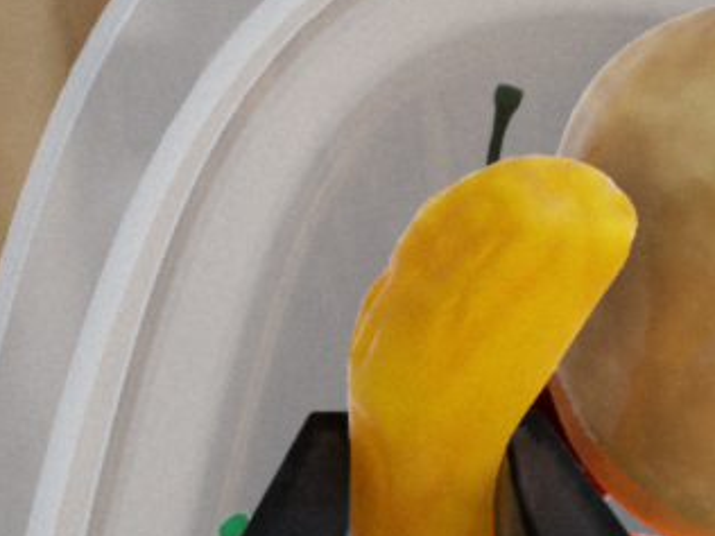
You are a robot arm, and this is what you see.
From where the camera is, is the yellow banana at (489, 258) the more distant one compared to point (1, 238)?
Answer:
no
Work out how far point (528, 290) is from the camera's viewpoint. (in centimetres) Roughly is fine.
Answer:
approximately 9 centimetres
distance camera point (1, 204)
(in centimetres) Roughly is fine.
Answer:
approximately 16 centimetres
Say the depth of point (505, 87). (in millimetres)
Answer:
approximately 125 millimetres
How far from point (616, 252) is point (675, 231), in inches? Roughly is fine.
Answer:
approximately 1 inch
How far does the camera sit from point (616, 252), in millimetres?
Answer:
approximately 89 millimetres
